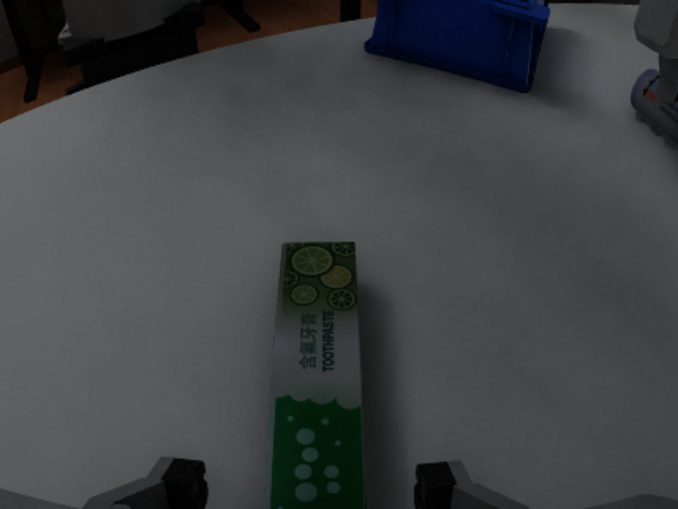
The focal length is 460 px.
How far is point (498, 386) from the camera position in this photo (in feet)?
0.64

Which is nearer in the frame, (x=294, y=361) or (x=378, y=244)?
(x=294, y=361)

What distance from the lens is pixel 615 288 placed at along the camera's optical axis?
0.23 m

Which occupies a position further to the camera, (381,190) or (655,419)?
(381,190)

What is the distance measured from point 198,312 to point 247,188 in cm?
9.3

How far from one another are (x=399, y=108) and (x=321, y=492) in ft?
0.94

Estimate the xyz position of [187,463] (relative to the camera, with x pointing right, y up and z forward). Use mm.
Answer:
(-48, -67, 131)

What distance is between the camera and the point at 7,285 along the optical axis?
0.748 feet

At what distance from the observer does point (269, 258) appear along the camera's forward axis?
0.24m

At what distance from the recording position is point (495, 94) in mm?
367

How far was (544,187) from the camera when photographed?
285mm

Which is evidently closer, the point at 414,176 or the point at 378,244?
the point at 378,244

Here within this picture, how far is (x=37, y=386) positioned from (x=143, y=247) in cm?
10.0

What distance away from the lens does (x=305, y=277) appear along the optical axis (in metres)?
0.20

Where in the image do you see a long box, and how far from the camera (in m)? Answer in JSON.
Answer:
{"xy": [324, 364], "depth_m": 0.173}

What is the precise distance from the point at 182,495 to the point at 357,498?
58 millimetres

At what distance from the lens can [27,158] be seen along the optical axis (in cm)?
31.2

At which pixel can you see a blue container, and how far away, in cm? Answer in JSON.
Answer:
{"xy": [444, 21], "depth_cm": 36.3}

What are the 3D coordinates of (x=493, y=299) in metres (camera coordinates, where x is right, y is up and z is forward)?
(0.079, -0.023, 0.226)
